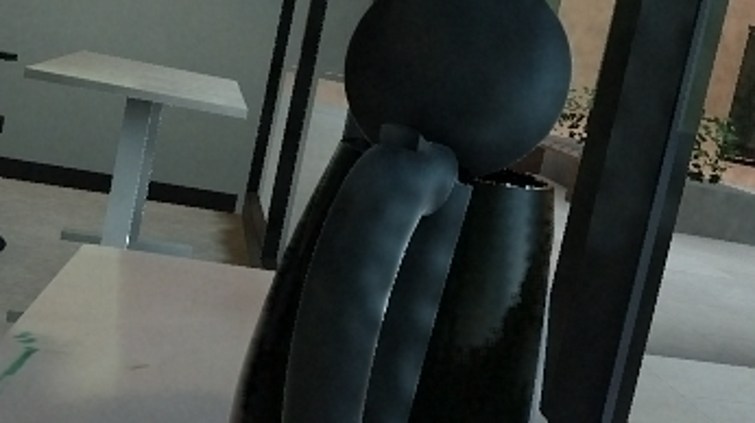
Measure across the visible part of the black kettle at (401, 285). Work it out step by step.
Actual size ≈ 13.3 cm
Edges: (279, 265), (547, 309)
Size in pixels = √((547 - 279)² + (309 - 265)²) = 272 px
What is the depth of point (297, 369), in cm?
34.1
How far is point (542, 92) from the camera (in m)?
0.430
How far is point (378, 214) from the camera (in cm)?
34.8
